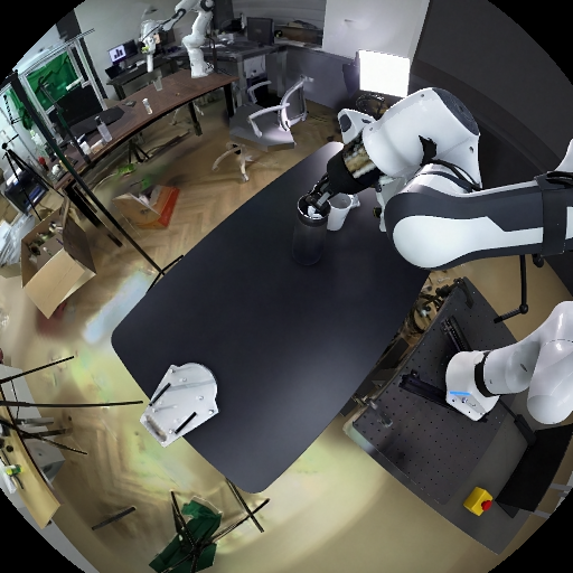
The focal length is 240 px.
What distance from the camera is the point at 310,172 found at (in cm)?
91.9

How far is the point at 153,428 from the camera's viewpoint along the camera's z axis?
1.766 feet

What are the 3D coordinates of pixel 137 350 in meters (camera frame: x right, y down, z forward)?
(-0.471, 0.203, 0.641)

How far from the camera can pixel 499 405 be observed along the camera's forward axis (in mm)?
530

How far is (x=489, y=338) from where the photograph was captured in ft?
2.04

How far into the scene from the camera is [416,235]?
0.20 meters

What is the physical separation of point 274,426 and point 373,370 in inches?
32.71

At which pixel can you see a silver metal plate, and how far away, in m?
(186, 391), 0.587 m

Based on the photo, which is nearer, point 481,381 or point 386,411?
point 481,381

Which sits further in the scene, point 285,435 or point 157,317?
point 157,317

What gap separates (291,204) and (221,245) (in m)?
0.30

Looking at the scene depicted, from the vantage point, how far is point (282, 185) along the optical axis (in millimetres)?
888

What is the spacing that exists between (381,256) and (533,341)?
21.80 inches

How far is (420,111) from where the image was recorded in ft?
0.58

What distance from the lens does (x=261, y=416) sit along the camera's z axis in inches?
23.03

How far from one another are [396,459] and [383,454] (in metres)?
0.05

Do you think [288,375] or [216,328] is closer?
[288,375]

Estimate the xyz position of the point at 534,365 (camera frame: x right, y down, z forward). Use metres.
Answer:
(0.513, 0.163, 0.289)
